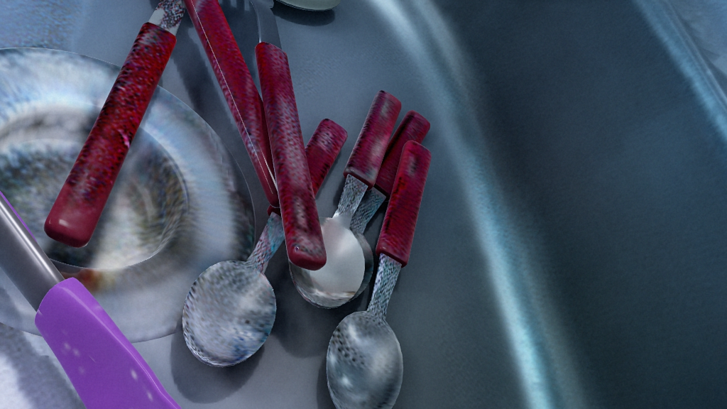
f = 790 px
Prompt: Work out how much farther the spot at pixel (511, 87) lies from the camera than the spot at pixel (253, 359) does. [centimetres] Just the number.
Response: 11.9

Prompt: Need depth of the fork seen at (272, 57) from the camera. [centimetres] Just the number.
Response: 28.8

Prompt: Give the 3D distance separating the spot at pixel (179, 164) and the fork seen at (272, 57). [centimetres] Just the number.
Response: 5.2

Prompt: Pick the farther one: the spot at pixel (355, 168) or the teaspoon seen at (331, 287).
Response: spot at pixel (355, 168)

Prompt: What depth does the camera see the spot at pixel (596, 240) at in centimetres? Just the number.
Response: 29.5

